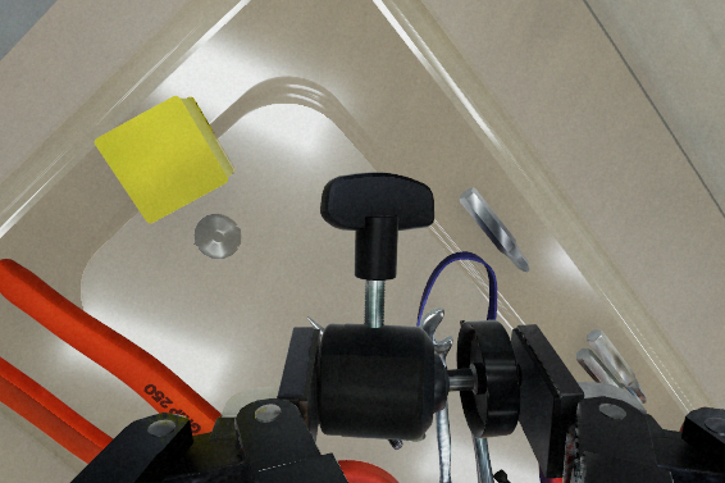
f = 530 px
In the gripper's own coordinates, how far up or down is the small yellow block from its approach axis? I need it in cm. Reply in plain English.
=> 5.5 cm up relative to the gripper axis.
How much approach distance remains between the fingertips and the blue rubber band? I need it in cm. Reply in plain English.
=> I'd say 5.3 cm.
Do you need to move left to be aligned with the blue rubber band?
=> no
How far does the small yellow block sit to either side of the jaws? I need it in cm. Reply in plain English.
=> I'd say 7.6 cm left.
